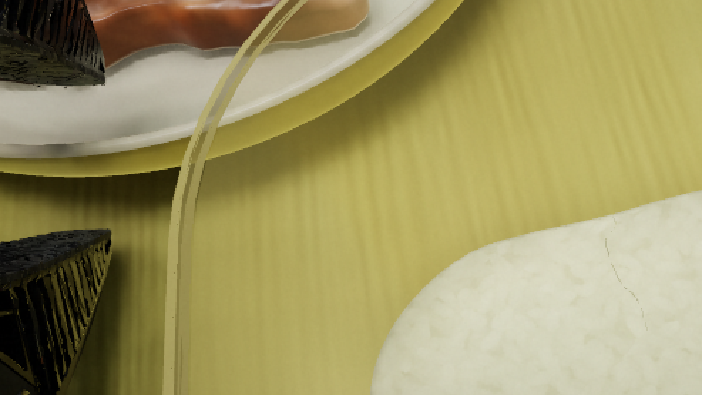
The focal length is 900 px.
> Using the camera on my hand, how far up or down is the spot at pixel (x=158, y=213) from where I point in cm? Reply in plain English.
A correction of 1.3 centimeters down.
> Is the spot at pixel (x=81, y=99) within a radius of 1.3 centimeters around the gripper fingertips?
no
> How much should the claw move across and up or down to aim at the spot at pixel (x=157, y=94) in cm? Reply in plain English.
0.6 centimeters to the right and 1.5 centimeters up should do it.
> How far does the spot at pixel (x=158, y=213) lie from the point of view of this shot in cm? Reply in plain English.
It's about 21.1 centimeters away.
